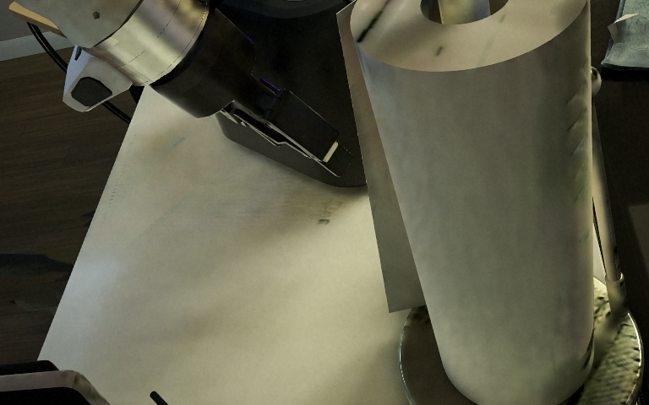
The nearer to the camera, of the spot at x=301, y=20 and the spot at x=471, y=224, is the spot at x=471, y=224.
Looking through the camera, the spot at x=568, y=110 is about 32 cm away.
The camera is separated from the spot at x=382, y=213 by 47 cm.
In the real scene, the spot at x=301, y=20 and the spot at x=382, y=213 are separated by 19 cm, point to point.
